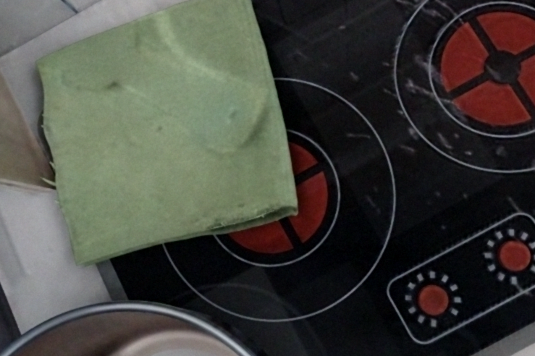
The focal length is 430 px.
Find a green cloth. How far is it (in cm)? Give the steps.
Position in the image: (140, 121)
Edges: (52, 156), (277, 98)
Size in pixels = √((277 − 52)² + (156 − 98)²) = 232 px
Actual size ≈ 10.4 cm
Depth = focal length × actual size ÷ size in pixels = 430 × 10.4 ÷ 232 = 19.3 cm
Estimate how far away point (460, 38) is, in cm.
18.7
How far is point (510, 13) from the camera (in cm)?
18.6
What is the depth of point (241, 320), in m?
0.18
